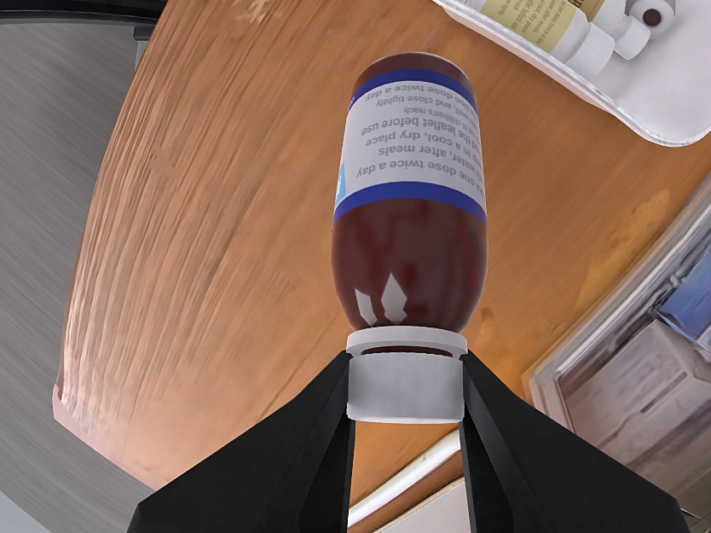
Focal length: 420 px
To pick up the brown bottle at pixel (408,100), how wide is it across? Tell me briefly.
The real-world width of the brown bottle at pixel (408,100) is close to 4.1 centimeters.
